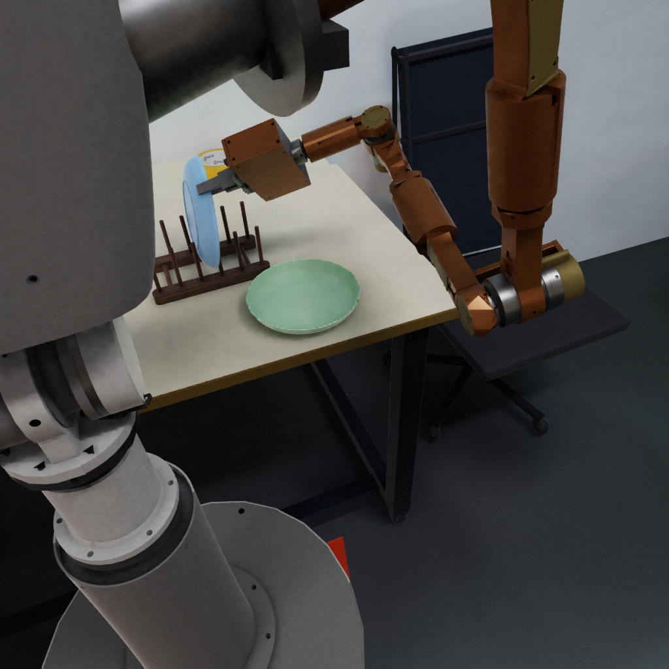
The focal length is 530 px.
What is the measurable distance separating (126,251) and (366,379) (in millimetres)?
1491

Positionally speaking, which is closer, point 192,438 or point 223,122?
point 223,122

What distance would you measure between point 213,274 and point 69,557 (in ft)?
1.700

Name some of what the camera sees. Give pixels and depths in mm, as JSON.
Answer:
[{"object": "wooden dish rack", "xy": [249, 244], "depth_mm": 1042}, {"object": "blue plate", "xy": [207, 244], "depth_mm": 871}, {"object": "green plate", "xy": [334, 287], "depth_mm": 941}]

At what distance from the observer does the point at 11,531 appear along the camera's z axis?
144.3 cm

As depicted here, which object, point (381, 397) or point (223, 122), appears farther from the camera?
point (381, 397)

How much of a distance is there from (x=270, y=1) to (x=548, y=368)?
169.5 centimetres

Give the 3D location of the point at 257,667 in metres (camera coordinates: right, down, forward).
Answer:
(-0.126, 0.541, 0.864)

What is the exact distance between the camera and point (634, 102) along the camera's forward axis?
179.1cm

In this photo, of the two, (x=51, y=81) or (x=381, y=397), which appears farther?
(x=381, y=397)

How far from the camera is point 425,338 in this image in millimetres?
951

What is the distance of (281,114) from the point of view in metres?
0.390

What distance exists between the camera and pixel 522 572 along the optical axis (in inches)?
51.37

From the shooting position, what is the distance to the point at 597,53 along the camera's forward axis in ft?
5.311

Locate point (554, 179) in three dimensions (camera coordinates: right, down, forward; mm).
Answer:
(211, -148, 509)

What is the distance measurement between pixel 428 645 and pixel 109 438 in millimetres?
1028

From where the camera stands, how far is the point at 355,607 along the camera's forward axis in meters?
0.934

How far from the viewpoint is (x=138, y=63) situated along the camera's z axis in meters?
0.298
